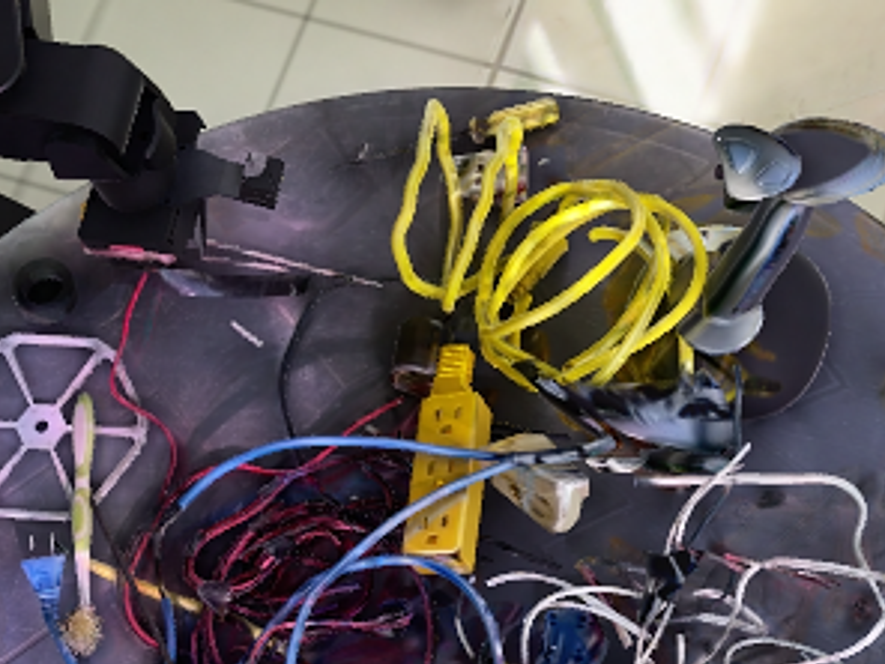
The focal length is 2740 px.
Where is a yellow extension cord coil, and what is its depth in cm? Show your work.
Position in the image: (656, 411)
Edges: (519, 385), (628, 189)
Apparent size = √((628 - 519)² + (385 - 189)²) = 224 px
Actual size ≈ 14.8 cm
Distance = focal length · actual size / apparent size = 2740 · 14.8 / 224 = 181.0 cm
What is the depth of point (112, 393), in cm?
190.4
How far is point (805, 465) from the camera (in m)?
1.85
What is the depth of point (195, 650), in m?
1.82
